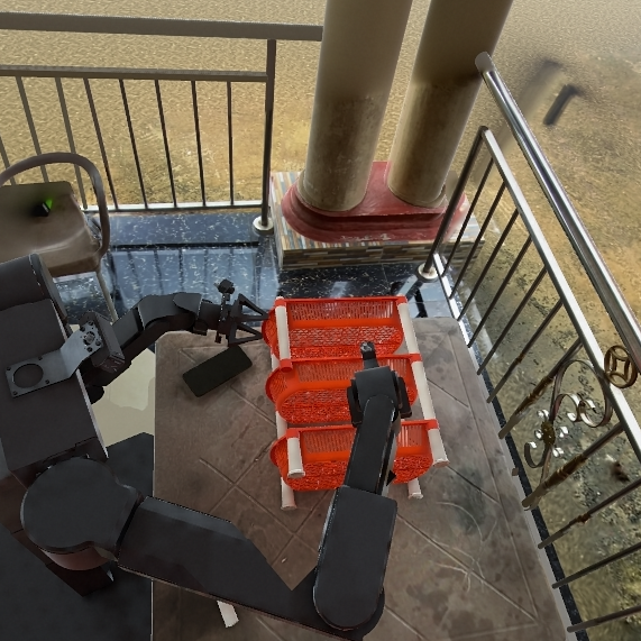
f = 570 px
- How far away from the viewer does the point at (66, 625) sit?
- 1.45 metres
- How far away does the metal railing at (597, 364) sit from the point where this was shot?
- 1.43 metres
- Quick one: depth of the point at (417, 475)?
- 1.25 metres
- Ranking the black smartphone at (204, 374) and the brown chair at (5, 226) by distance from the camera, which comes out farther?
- The brown chair
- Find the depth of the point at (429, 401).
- 1.18 metres
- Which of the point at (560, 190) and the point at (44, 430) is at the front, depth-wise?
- The point at (44, 430)
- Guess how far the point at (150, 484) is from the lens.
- 1.68 metres
